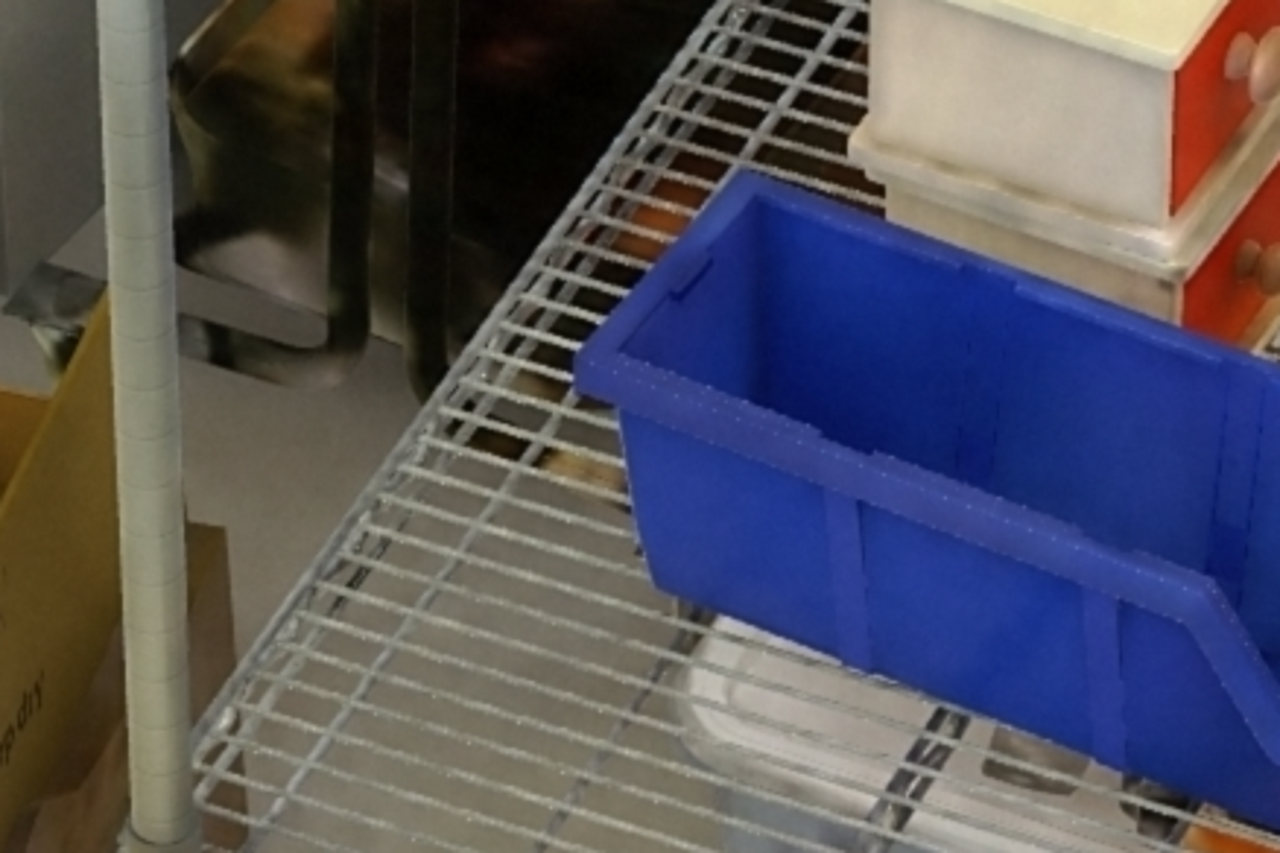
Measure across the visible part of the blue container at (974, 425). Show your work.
Actual size ≈ 17.5 cm
Edges: (911, 686), (1062, 283)
Size in pixels = √((1062 − 911)² + (686 − 283)²) = 430 px
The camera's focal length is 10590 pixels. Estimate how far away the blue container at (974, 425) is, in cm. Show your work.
Distance = focal length × actual size / size in pixels = 10590 × 17.5 / 430 = 431.0 cm
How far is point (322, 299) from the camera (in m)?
5.420
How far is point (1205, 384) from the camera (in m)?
4.285
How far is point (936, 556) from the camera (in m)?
4.243
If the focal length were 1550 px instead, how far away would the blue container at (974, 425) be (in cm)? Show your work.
Distance = focal length × actual size / size in pixels = 1550 × 17.5 / 430 = 63.1 cm
